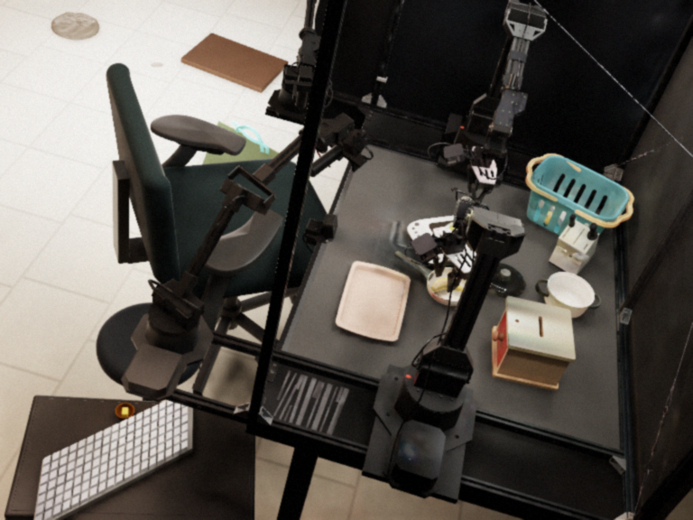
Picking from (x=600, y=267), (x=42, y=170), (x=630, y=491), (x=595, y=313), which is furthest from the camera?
(x=42, y=170)

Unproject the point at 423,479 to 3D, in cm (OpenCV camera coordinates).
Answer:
(14.0, 39.9, 150.0)

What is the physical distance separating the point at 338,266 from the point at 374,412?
1.440 feet

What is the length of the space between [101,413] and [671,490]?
1189 millimetres

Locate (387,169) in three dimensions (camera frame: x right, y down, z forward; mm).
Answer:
(113, -250, 2273)

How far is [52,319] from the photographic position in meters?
2.649

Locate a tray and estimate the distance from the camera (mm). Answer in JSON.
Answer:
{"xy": [379, 298], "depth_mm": 1903}

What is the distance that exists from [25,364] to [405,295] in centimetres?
128.3

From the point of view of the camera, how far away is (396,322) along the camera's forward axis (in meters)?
1.851

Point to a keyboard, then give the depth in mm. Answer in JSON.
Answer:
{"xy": [151, 450], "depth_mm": 1773}

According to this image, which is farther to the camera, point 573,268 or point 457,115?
point 457,115

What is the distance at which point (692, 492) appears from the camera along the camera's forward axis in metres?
2.622

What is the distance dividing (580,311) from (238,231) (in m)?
0.867

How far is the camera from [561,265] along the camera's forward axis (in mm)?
2089

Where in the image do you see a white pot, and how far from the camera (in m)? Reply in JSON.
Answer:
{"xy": [568, 292], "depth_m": 2.033}

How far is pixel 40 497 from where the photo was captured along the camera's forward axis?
165.2 centimetres

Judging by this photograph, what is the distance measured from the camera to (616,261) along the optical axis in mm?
2146

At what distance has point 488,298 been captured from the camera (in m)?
1.976

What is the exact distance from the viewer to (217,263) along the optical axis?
6.622 ft

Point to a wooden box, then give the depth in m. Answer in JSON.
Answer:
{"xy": [517, 340], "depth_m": 1.735}

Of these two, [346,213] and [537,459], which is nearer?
[537,459]

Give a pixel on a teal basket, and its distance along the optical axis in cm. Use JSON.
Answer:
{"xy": [604, 187], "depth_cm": 220.5}
